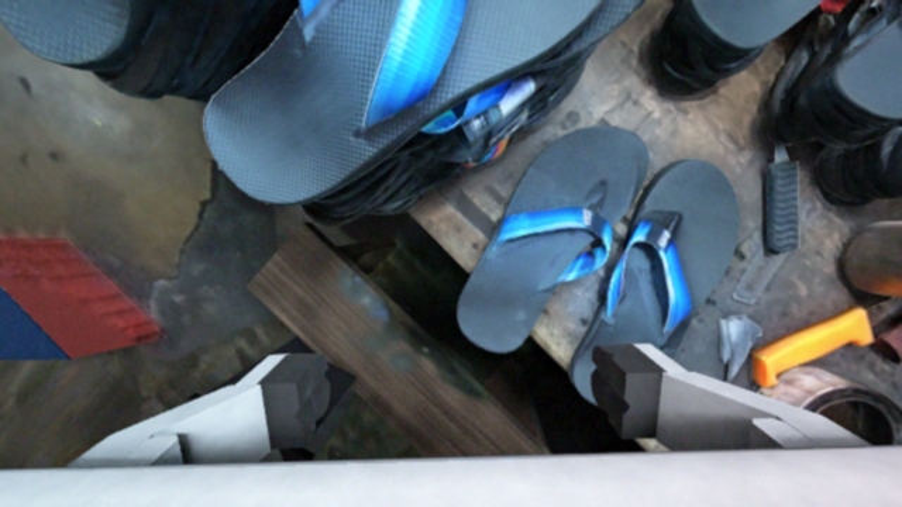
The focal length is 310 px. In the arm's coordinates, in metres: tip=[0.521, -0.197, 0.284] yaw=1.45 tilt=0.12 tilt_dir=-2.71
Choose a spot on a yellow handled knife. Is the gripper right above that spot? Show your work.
Yellow handled knife: pixel (825, 333)
Going straight down, the gripper lands at: (468, 264)
Offset right in the picture ≈ 0.365 m
Offset up in the picture ≈ -0.078 m
Picture right, in the arm's axes = (cos(yaw), sin(yaw)) = (cos(1.45), sin(1.45)) = (0.121, 0.993)
Picture up, in the arm's axes = (-sin(yaw), cos(yaw)) = (-0.993, 0.121)
Move = offset right · picture right + offset up · picture up = 0.365 · (0.121, 0.993) + (-0.078) · (-0.993, 0.121) = (0.122, 0.353) m
Target = tip + move = (0.521, -0.197) + (0.122, 0.353) = (0.643, 0.156) m
Length of the move = √(0.122² + 0.353²) = 0.373 m
Lined up (within 0.02 m)? 0.373 ≥ 0.02, so no
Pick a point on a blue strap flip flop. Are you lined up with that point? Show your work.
Blue strap flip flop: pixel (692, 258)
Going straight down, the gripper lands at: (468, 264)
Offset right in the picture ≈ 0.239 m
Offset up in the picture ≈ 0.002 m
Picture right, in the arm's axes = (cos(yaw), sin(yaw)) = (cos(1.45), sin(1.45)) = (0.121, 0.993)
Picture up, in the arm's axes = (-sin(yaw), cos(yaw)) = (-0.993, 0.121)
Move = offset right · picture right + offset up · picture up = 0.239 · (0.121, 0.993) + 0.002 · (-0.993, 0.121) = (0.027, 0.238) m
Target = tip + move = (0.521, -0.197) + (0.027, 0.238) = (0.548, 0.041) m
Length of the move = √(0.027² + 0.238²) = 0.240 m
Lined up (within 0.02 m)? 0.240 ≥ 0.02, so no
